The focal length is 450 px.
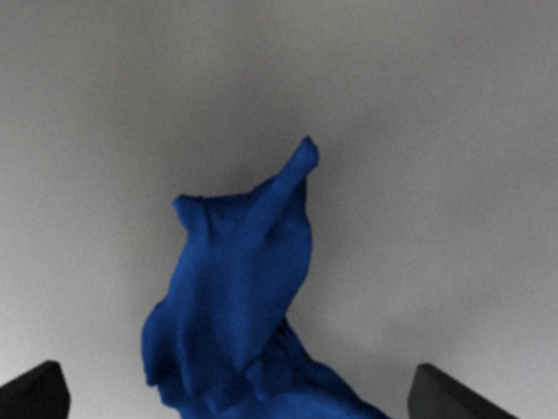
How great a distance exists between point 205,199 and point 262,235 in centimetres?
2.4

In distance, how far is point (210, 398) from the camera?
4.16 inches

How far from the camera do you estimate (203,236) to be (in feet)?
0.323

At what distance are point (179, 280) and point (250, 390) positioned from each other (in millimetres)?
40

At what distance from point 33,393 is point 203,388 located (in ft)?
0.137

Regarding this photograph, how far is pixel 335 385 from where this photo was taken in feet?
0.424

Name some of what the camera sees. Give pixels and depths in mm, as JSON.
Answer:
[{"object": "blue cloth", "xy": [237, 280], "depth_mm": 90}]

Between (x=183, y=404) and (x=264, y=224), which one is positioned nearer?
(x=264, y=224)

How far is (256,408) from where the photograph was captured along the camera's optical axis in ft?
0.411

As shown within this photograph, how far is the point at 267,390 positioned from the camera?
0.099 m

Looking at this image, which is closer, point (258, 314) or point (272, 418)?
point (258, 314)

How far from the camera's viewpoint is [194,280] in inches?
3.81

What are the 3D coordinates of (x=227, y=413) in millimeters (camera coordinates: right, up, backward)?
(-14, -59, -120)

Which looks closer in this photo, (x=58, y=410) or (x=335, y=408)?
(x=58, y=410)

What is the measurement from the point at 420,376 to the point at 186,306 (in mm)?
56

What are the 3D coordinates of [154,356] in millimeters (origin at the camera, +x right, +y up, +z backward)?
(-31, -37, -107)

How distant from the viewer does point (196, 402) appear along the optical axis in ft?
0.389

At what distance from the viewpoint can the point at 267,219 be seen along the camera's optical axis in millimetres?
84
